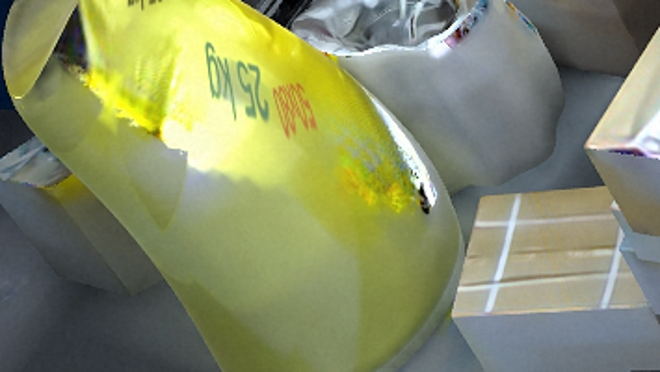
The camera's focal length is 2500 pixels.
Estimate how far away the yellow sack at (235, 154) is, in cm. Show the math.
Real span ≈ 43.7 cm
Endpoints: (133, 236), (343, 69)
Apparent span = √((343 − 133)² + (236 − 69)²) = 268 px
Distance from the camera = focal length × real span / apparent span = 2500 × 43.7 / 268 = 407.6 cm
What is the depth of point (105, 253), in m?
4.47
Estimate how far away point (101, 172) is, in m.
3.94
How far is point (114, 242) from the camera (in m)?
4.47
